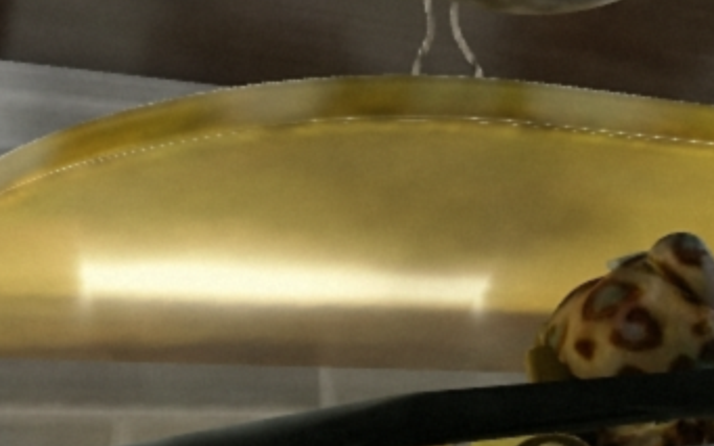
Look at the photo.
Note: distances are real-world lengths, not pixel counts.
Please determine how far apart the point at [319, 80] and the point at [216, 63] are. 19.2 cm
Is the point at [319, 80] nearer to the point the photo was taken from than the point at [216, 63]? yes
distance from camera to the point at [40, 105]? 29.3 cm
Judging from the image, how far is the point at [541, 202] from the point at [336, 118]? 5.0 cm
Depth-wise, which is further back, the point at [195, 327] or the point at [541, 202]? the point at [195, 327]
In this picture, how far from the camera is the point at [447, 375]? 27.5 cm
